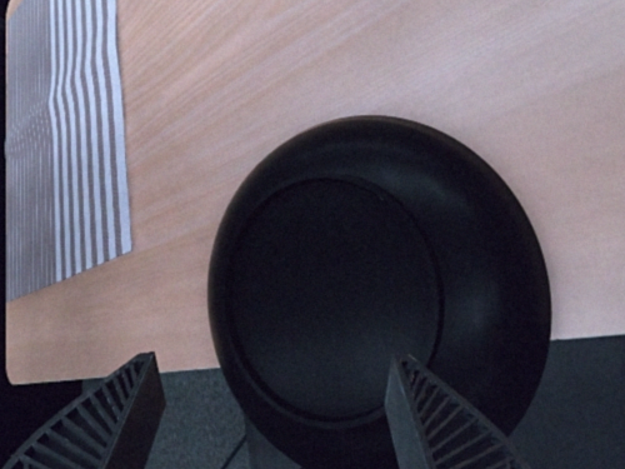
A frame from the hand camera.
The 3D distance between the surface at (565, 317) and the surface at (328, 459) comes to 132 millimetres.
Looking through the camera, the surface at (328, 459) is about 194 millimetres away.
From the lens, the surface at (51, 237) is about 426 millimetres away.
The camera depth at the surface at (230, 96) is 285 millimetres.
